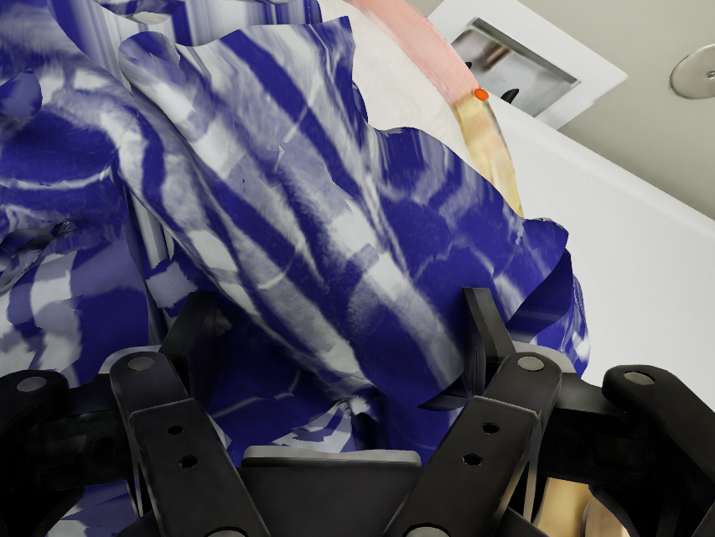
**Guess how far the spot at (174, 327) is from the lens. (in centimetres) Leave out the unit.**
15.4

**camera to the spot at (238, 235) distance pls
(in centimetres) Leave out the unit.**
14.6

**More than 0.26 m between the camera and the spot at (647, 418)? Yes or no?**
No

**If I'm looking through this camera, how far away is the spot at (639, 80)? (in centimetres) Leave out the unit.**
94.0

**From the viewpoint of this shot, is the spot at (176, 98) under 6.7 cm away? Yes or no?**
No

